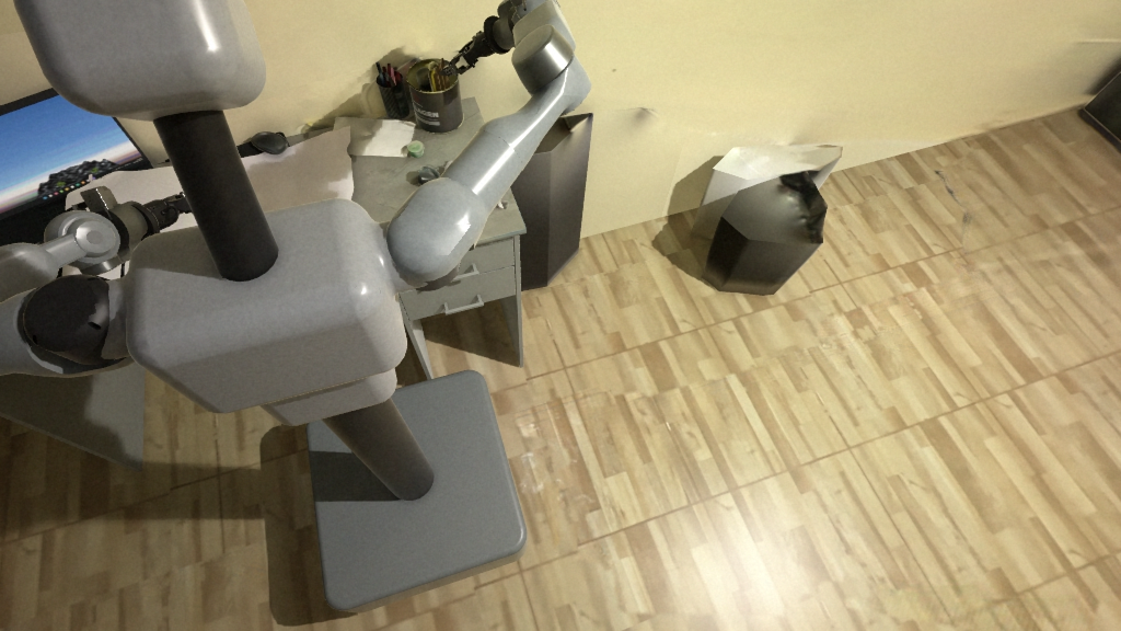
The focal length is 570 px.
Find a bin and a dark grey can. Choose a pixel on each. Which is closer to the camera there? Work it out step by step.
Bin: pixel (737, 261), depth ~ 213.6 cm
Dark grey can: pixel (439, 105), depth ~ 145.9 cm
Compare the depths: 145.9 < 213.6
Answer: dark grey can
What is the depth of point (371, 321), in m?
0.733
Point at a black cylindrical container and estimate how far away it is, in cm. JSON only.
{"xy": [396, 102], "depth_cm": 151.1}
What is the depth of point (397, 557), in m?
1.577
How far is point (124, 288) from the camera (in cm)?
70.0
